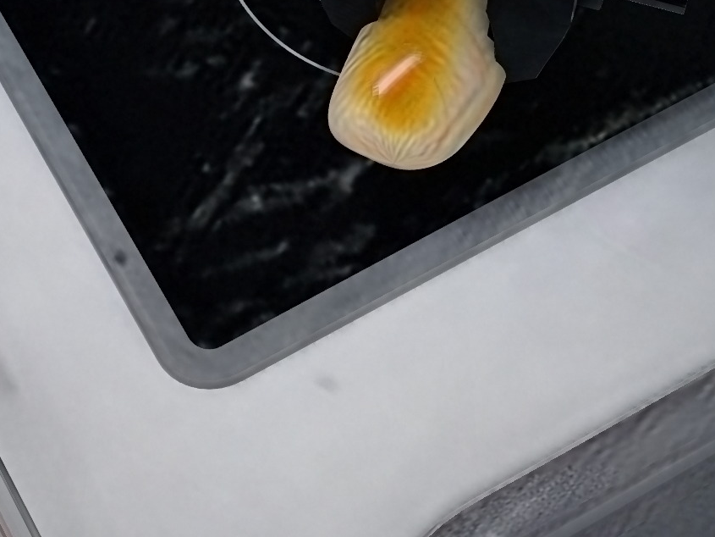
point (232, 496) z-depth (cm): 45
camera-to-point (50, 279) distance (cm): 47
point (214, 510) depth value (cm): 45
